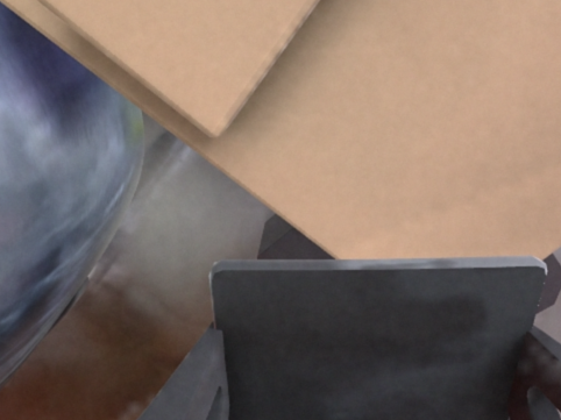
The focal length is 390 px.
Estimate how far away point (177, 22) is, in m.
0.142
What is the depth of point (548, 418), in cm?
8.6
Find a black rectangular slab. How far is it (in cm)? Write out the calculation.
Location: (416, 329)
Edges: (224, 360), (520, 355)
Apparent size = √((520 - 224)² + (360 - 355)²) = 296 px
Real size ≈ 6.8 cm
Depth = focal length × real size / apparent size = 390 × 6.8 / 296 = 9.0 cm
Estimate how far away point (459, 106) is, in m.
0.184
